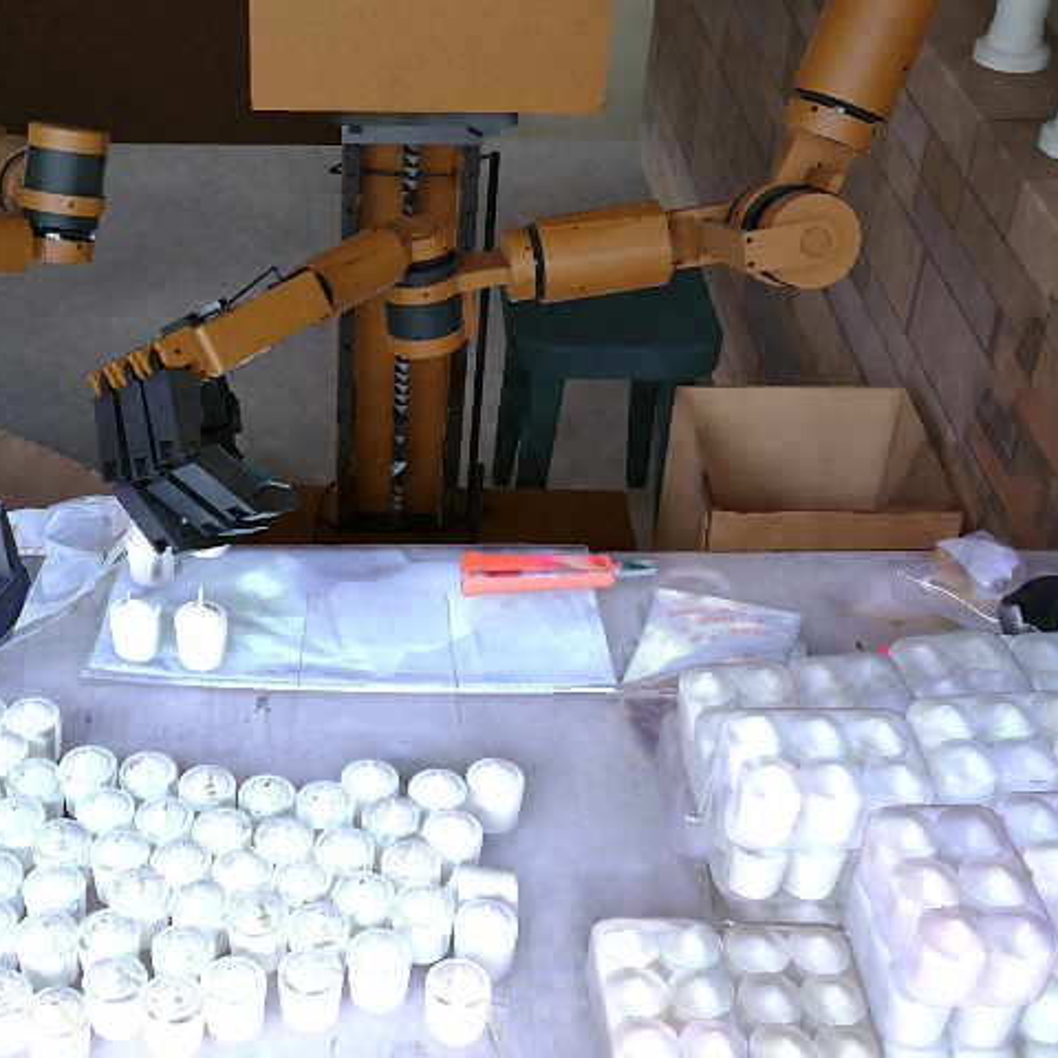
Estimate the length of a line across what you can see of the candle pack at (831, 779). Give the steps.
Real size ≈ 12.7 cm
Opposite edges: (711, 779), (931, 779)
Size in pixels = 931 − 711 = 220 px
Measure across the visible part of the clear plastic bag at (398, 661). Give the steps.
Real size ≈ 11.4 cm
Opposite edges: (300, 657), (453, 664)
Size in pixels = √((453 − 300)² + (664 − 657)²) = 153 px
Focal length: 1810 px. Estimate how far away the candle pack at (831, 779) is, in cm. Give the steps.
Distance = focal length × real size / size in pixels = 1810 × 12.7 / 220 = 104.5 cm
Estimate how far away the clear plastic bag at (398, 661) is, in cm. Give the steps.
Distance = focal length × real size / size in pixels = 1810 × 11.4 / 153 = 134.9 cm
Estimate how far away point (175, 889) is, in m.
1.138
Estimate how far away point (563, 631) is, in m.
1.377
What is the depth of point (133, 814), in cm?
118.3
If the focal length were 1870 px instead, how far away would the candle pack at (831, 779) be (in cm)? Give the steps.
Distance = focal length × real size / size in pixels = 1870 × 12.7 / 220 = 108.0 cm
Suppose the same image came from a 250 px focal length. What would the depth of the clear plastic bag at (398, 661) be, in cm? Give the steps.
Distance = focal length × real size / size in pixels = 250 × 11.4 / 153 = 18.6 cm
